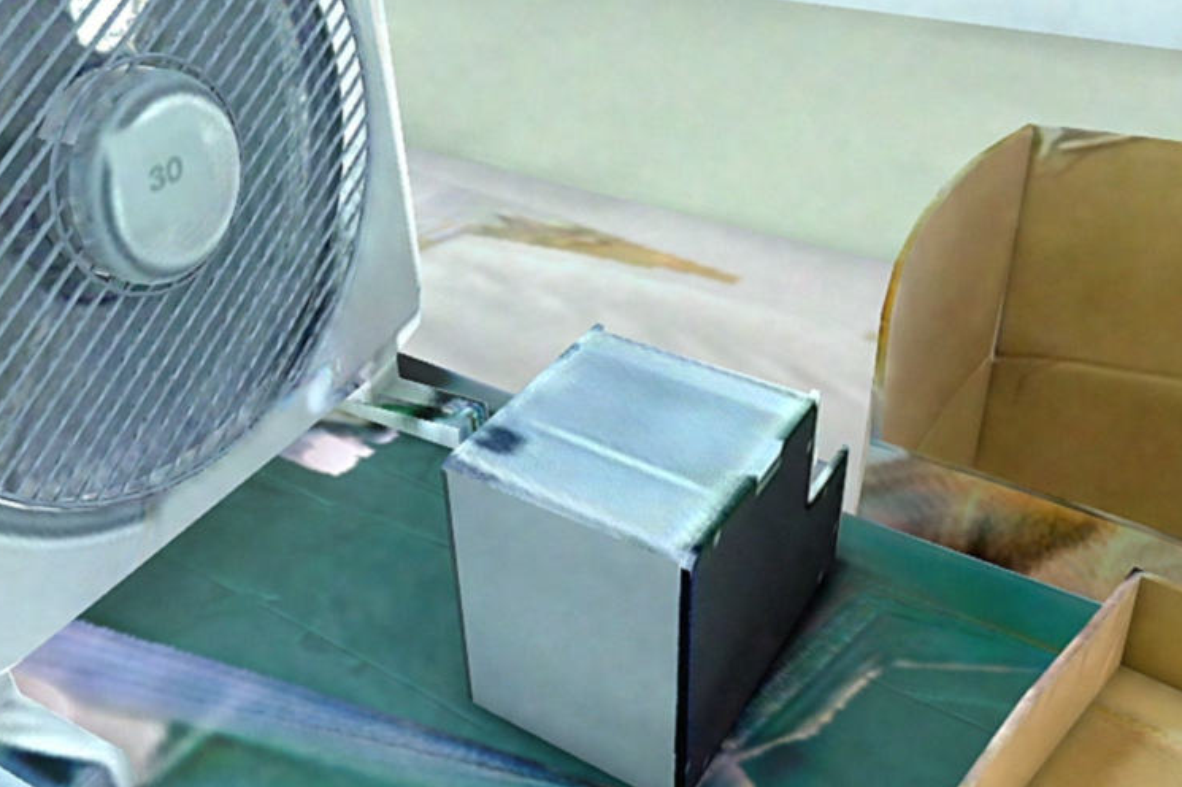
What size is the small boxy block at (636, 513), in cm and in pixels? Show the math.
True span ~ 18.9 cm
Opposite edges: (523, 729), (715, 365)
Apparent span = sqrt((715 - 523)**2 + (729 - 365)**2) = 412 px
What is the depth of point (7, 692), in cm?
52.2
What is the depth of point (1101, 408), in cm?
112.5
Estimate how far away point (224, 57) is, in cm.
57.0
